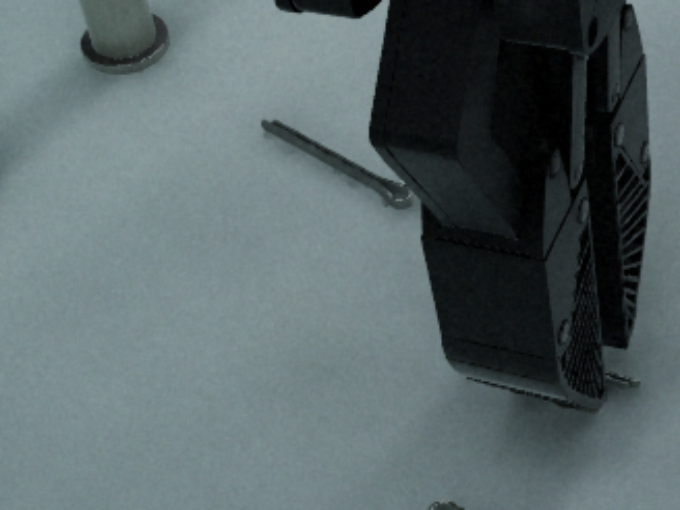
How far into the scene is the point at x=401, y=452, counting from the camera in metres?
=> 0.328 m
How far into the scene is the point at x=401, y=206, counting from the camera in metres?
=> 0.377 m
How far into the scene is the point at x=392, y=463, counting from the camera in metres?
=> 0.327 m
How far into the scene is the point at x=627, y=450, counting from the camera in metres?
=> 0.322 m
